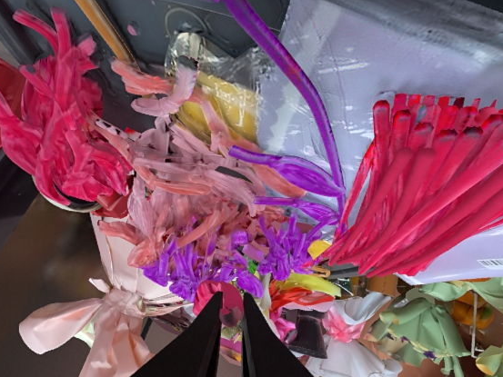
> What side-to-side motion aligns the claw with the pale pink flower @ <215, 123>?
0.019m to the left.
> what in-plane offset gets the end effector aligned with the loose purple petal @ <298, 172> in the wrist cam view
0.054m to the right and 0.028m up.
> Quick sanity check: is the pink pipe cleaners @ <476, 171> closer than 0.3m to the end effector tips? Return a boolean.
True
> The loose purple petal @ <298, 172>: how far in front of the fingers, along the direction the hand points?
0.135m.
> in gripper frame, up/down to the pale pink flower @ <215, 123>?
0.070m up.
